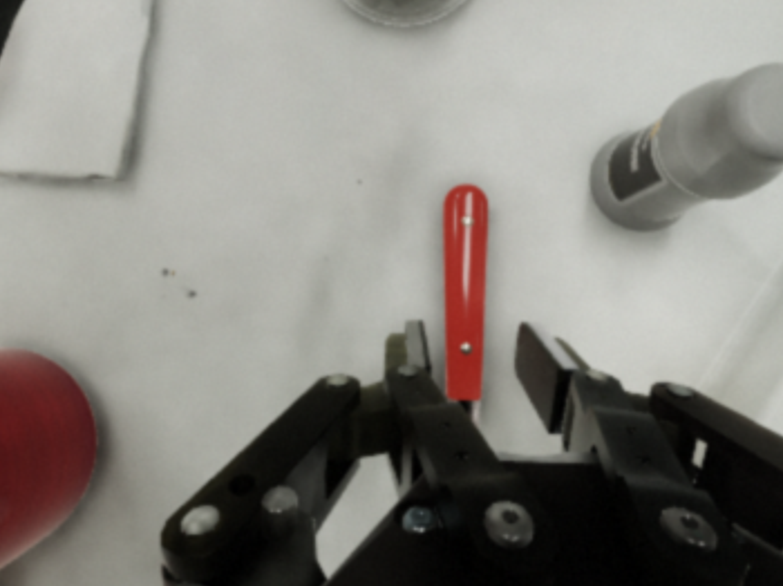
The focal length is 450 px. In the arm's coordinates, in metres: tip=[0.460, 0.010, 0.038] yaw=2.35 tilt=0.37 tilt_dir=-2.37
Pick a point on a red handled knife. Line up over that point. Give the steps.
Red handled knife: pixel (468, 370)
Spot straight below the gripper: (463, 344)
Offset right in the picture ≈ 0.002 m
Offset up in the picture ≈ -0.009 m
Picture right, in the arm's axes = (cos(yaw), sin(yaw)) = (cos(2.35), sin(2.35)) = (-0.703, 0.711)
Picture up, in the arm's axes = (-sin(yaw), cos(yaw)) = (-0.711, -0.703)
Move = offset right × picture right + offset up × picture up = 0.002 × (-0.703, 0.711) + (-0.009) × (-0.711, -0.703) = (0.005, 0.008) m
Goal = tip + move = (0.460, 0.010) + (0.005, 0.008) = (0.465, 0.018) m
Distance to move = √(0.005² + 0.008²) = 0.009 m
Lined up already (within 0.02 m)? 0.009 < 0.02, so yes
